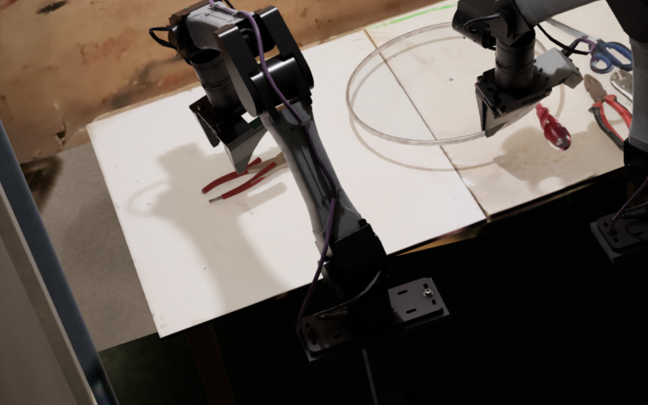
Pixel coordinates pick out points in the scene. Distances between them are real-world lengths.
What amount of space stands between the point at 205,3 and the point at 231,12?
135 mm

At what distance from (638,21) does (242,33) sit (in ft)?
1.697

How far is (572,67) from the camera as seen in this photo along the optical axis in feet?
7.011

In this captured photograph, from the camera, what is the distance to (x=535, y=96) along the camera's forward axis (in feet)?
6.973

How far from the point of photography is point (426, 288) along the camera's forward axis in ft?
6.642

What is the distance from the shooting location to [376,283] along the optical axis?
6.396 feet

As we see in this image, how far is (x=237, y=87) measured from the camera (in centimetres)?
190.0

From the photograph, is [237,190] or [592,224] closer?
[592,224]

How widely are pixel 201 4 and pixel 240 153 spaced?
25.2 centimetres

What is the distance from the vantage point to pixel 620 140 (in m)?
2.203

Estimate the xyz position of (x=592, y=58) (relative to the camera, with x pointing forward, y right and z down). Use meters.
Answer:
(2.367, 0.453, -0.243)

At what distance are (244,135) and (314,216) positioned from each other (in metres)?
0.293

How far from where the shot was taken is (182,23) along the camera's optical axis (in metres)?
2.057

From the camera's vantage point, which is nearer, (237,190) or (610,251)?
(610,251)

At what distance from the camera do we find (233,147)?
2167mm

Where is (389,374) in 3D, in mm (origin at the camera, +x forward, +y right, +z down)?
(2069, 97, 254)

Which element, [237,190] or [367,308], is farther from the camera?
[237,190]
